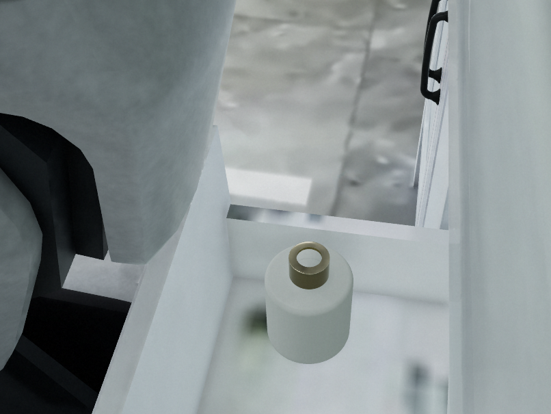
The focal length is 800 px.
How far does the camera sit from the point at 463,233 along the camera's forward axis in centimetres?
34.2

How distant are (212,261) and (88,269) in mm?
311

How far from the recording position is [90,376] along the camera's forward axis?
3.068 ft

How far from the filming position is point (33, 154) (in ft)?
1.061

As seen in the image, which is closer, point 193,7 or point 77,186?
point 193,7

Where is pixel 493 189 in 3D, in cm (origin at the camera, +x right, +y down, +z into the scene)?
(9.7, -0.8, 35.1)

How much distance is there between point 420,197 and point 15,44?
87.6cm

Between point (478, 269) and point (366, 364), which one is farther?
point (366, 364)

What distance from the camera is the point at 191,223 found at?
0.540 metres

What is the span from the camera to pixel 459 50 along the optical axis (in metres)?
0.426

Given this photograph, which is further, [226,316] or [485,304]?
[226,316]

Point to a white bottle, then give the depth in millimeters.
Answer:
(311, 331), 583 millimeters

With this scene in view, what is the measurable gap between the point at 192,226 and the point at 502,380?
29.5 centimetres

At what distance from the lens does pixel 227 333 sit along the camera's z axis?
643 millimetres

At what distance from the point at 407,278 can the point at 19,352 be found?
1.287 feet

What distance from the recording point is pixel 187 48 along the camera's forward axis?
1.035ft

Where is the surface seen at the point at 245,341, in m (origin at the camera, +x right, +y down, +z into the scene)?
(-0.024, 0.107, 0.637)

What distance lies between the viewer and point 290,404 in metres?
0.599
